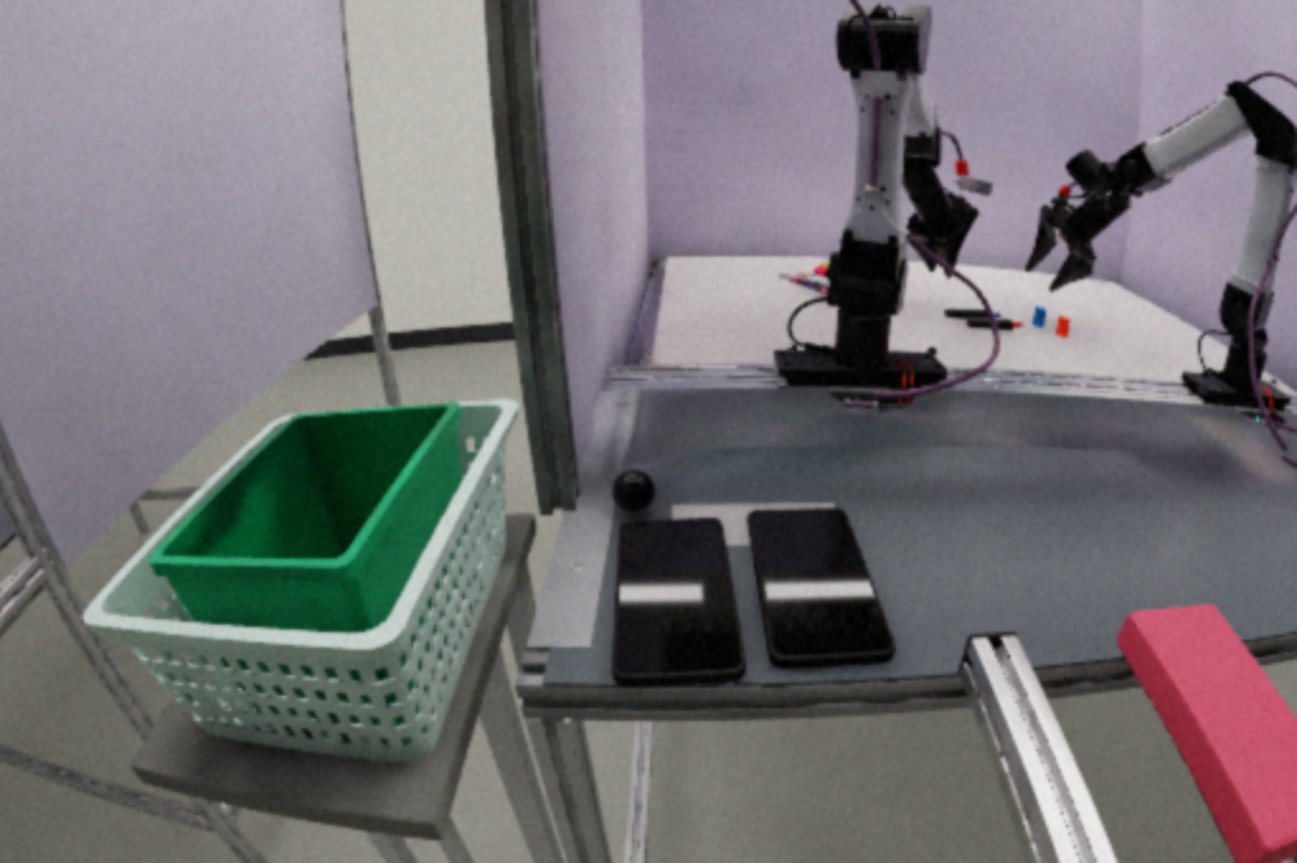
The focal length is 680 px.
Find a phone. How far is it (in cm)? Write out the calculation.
Location: (678, 618)
Endpoints: (614, 605), (735, 599)
Size in the image = √((735 − 614)² + (605 − 599)²) = 121 px
Real size ≈ 7.5 cm
Depth = focal length × real size ÷ size in the image = 680 × 7.5 ÷ 121 = 42.1 cm
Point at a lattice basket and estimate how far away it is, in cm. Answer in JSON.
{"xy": [186, 686], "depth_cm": 29.5}
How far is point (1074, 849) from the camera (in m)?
0.228
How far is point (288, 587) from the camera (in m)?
0.276
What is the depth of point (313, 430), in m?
0.414
